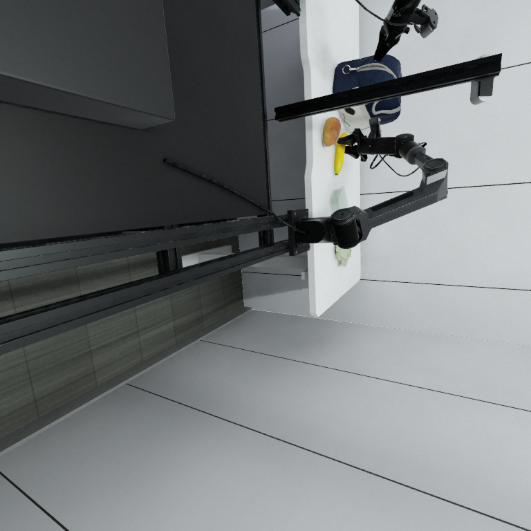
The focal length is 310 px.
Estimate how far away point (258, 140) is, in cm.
74.7
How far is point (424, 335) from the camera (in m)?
1.48
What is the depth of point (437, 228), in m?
1.40
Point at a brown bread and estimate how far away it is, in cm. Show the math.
Pixel: (332, 137)
Edge pixels: (327, 146), (335, 116)
Apparent span = sqrt((335 - 327)**2 + (146 - 116)**2) = 31 px
True span ~ 10.7 cm
Distance = focal length * true span / apparent span = 310 * 10.7 / 31 = 107.0 cm
